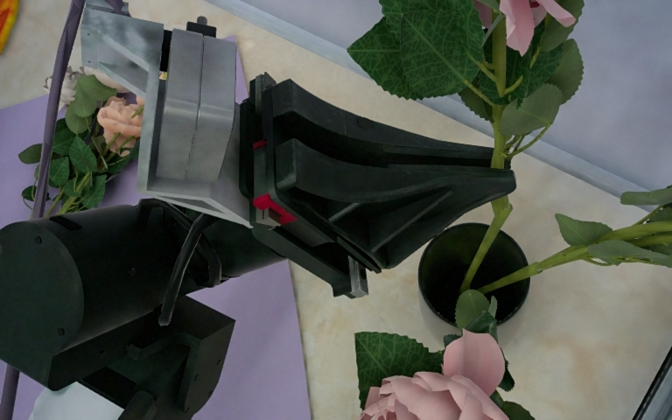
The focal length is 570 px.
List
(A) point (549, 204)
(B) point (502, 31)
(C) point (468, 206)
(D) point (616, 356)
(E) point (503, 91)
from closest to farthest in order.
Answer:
1. (B) point (502, 31)
2. (E) point (503, 91)
3. (C) point (468, 206)
4. (D) point (616, 356)
5. (A) point (549, 204)

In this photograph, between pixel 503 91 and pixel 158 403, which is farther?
pixel 158 403

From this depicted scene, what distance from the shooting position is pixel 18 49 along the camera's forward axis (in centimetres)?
82.0

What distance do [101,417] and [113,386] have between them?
0.053ft

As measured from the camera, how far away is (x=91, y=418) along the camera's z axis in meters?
0.297

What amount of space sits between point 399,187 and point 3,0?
0.810m

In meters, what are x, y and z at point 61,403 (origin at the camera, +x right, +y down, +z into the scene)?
(-0.144, 0.102, 0.302)

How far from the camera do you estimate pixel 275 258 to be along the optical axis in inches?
11.23

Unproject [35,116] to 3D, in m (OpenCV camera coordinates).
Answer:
(-0.406, -0.126, 0.775)

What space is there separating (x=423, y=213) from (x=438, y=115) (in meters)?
0.393

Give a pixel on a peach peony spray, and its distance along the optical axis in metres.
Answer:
(121, 129), 0.678 metres

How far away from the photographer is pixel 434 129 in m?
0.647

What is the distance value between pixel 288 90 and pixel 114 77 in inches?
2.79

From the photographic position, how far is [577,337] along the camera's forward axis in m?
0.554

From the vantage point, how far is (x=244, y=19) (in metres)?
0.756

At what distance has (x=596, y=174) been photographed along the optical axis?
23.64 inches

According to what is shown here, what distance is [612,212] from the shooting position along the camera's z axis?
1.902 ft

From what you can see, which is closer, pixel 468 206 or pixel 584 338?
pixel 468 206
